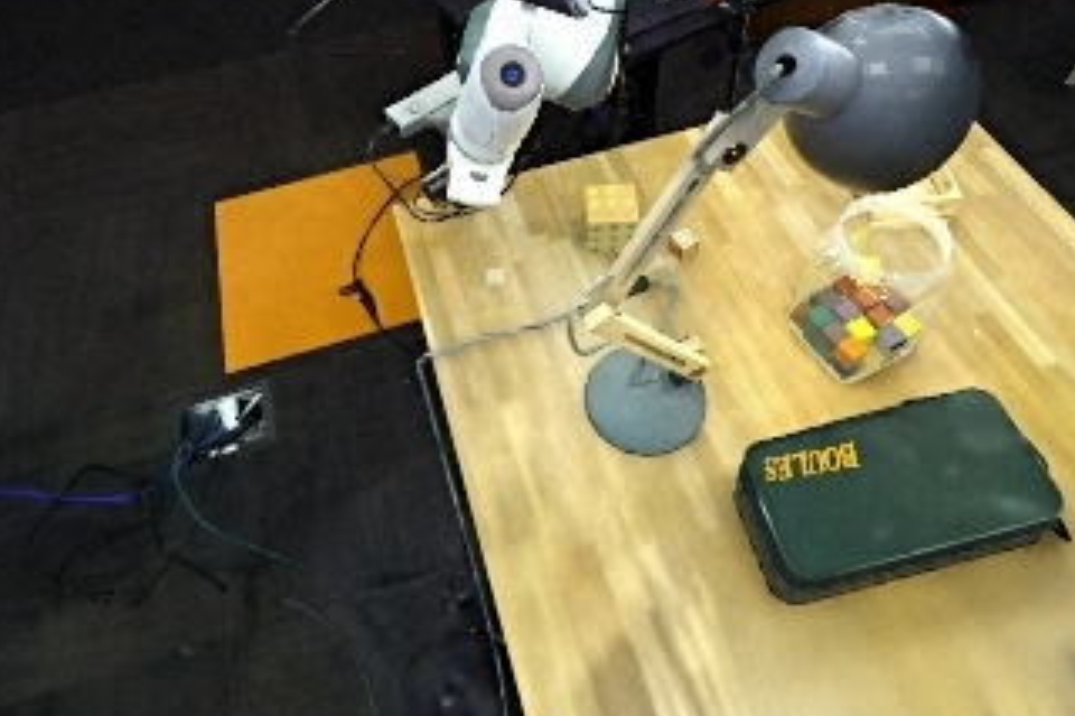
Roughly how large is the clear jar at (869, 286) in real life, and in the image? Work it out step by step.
True size ~ 21.8 cm
Opposite edges: (823, 363), (920, 201)
Size in the image = sqrt((920 - 823)**2 + (363 - 201)**2) = 189 px
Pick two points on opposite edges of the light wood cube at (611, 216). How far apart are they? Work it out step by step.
True size ~ 9.2 cm
Opposite edges: (611, 185), (611, 252)
Size in the image = 252 - 185 = 67 px
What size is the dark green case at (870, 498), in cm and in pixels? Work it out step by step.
True size ~ 30.7 cm
Opposite edges: (746, 529), (1041, 457)
Size in the image = sqrt((1041 - 746)**2 + (529 - 457)**2) = 304 px
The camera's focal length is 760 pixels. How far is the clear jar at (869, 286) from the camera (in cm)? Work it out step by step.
Depth = focal length * true size / size in the image = 760 * 21.8 / 189 = 87.7 cm
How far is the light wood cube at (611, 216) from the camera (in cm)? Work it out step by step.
Depth = focal length * true size / size in the image = 760 * 9.2 / 67 = 104.4 cm
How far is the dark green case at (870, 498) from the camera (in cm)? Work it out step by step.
Depth = focal length * true size / size in the image = 760 * 30.7 / 304 = 76.8 cm
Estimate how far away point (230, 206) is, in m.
2.175
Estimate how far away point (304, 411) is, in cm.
176.2
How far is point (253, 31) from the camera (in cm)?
268.9
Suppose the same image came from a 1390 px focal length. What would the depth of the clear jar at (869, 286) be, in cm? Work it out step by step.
Depth = focal length * true size / size in the image = 1390 * 21.8 / 189 = 160.3 cm
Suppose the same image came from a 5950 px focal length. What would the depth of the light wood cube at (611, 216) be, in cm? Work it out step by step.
Depth = focal length * true size / size in the image = 5950 * 9.2 / 67 = 817.0 cm
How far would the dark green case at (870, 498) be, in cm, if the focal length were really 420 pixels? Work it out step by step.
Depth = focal length * true size / size in the image = 420 * 30.7 / 304 = 42.4 cm
